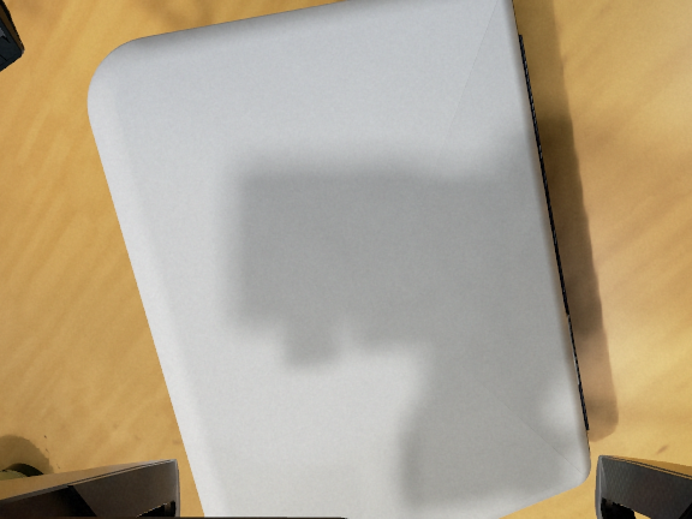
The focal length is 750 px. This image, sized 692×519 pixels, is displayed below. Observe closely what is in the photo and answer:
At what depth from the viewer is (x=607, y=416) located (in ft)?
1.376

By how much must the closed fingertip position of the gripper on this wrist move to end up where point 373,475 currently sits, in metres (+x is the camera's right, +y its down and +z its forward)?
(0.002, 0.048, 0.180)

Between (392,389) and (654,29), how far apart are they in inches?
8.46

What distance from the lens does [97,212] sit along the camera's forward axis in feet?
1.798

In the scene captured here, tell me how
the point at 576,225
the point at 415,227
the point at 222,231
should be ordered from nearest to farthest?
1. the point at 222,231
2. the point at 415,227
3. the point at 576,225

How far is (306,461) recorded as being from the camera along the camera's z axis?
34.3 centimetres

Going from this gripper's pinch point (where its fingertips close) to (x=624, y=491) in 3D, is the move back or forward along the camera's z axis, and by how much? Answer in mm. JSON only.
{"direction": "back", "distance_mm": 27}

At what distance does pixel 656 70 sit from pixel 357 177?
160 mm

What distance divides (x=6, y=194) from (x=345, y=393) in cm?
36.7

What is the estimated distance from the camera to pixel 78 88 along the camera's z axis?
524mm

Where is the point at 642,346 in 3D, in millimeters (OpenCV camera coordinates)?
(161, 47, 400)

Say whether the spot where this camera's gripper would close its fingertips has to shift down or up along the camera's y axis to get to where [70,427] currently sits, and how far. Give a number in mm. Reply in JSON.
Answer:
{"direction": "down", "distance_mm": 83}

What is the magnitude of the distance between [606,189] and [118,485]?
316mm

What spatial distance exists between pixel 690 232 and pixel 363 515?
21.6 centimetres

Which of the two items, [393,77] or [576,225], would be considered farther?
[576,225]

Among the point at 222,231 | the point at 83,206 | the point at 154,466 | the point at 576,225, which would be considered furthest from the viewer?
the point at 83,206

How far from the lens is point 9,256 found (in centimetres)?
60.2

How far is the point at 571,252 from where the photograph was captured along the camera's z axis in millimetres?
403

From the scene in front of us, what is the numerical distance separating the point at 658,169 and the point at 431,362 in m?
0.152

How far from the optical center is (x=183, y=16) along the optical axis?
472mm

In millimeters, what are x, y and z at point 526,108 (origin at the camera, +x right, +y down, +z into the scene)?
(87, -72, 356)

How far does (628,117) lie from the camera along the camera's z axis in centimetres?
37.1

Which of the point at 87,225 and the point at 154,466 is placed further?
the point at 87,225

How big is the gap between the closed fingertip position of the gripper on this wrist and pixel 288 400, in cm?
16.8

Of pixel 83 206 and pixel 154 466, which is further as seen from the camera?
pixel 83 206

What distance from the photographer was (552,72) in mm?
382

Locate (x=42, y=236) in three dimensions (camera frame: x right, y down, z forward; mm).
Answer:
(-228, -18, 579)
